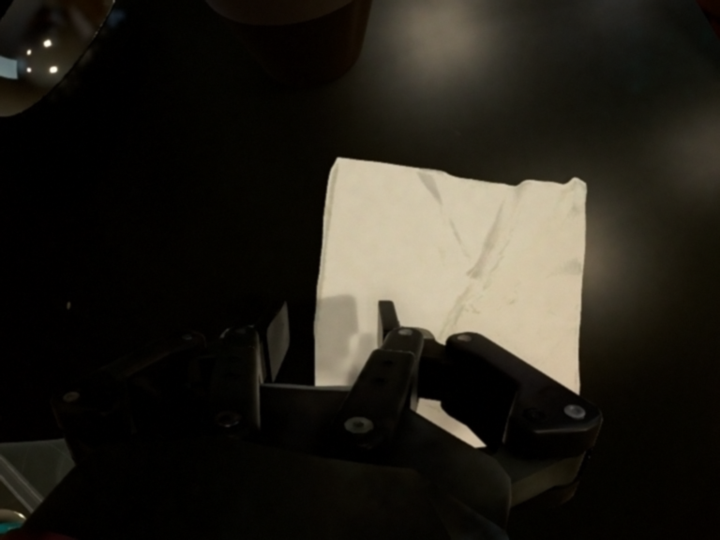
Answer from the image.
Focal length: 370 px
between point (682, 26) and point (517, 391) which is further from camera Point (682, 26).
How far is point (593, 274) from me, looking through this camera? Approximately 7.5 in.
Find the depth of point (75, 314). Approximately 7.5 in.
What's the z-distance of point (199, 138) from the camera? Approximately 7.3 in.
Please compute the straight-line distance between point (75, 314) and point (390, 151). Approximately 8.7 in.
